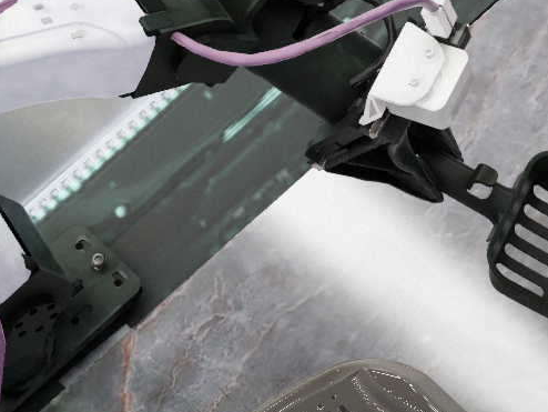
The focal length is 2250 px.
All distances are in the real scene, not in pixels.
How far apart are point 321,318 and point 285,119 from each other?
6.28 inches

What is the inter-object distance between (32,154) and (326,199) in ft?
0.71

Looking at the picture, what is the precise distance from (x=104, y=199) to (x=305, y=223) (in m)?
0.14

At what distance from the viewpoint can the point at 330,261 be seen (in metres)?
1.56

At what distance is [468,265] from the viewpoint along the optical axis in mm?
1557

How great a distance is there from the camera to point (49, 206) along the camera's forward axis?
159.9 centimetres

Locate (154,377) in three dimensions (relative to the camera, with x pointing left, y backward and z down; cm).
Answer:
(8.1, -153.3, 11.7)

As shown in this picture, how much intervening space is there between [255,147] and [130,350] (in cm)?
17.8

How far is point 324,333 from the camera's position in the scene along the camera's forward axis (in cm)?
154.0

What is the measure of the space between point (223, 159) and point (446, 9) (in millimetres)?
370

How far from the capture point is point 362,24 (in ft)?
3.94

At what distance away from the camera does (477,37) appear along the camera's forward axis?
64.51 inches

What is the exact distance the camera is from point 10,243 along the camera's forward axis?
139.0 cm

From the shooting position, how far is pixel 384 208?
158.1 cm

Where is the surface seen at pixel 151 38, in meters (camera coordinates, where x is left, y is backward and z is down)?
(0.068, -1.255, -0.093)

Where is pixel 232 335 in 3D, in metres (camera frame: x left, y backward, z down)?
(0.029, -1.544, 0.089)

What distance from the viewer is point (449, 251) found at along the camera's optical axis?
5.127 ft
